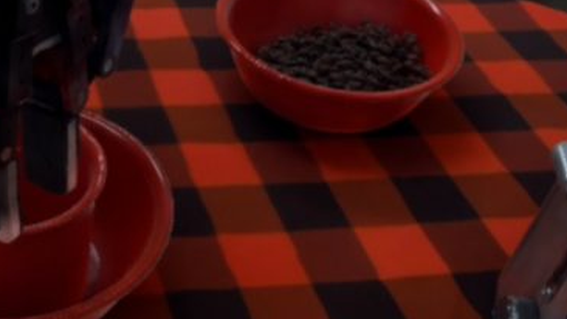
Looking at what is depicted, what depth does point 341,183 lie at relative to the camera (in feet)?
1.964

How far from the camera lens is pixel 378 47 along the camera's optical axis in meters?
0.659

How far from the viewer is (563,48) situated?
2.508 feet

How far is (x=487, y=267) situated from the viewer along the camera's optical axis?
0.562 metres

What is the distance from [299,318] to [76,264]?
0.406 ft

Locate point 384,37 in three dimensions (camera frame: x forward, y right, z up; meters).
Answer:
(0.682, 0.070, 0.085)

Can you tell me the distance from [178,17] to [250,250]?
242 millimetres

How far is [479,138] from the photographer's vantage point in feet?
2.155

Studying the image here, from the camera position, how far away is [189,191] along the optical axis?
57.1cm

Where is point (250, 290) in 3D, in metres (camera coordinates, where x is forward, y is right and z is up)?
(0.518, -0.018, -0.069)

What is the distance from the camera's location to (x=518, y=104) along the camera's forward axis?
2.281 feet

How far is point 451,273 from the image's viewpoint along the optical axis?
553 millimetres

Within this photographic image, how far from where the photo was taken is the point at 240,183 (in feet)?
1.915

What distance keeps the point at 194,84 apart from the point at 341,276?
0.614 feet

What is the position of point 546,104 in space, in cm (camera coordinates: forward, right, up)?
(70.1, 18.3, 3.9)

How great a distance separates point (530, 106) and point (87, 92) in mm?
417

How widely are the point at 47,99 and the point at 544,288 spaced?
0.244m

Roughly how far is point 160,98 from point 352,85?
0.126 meters
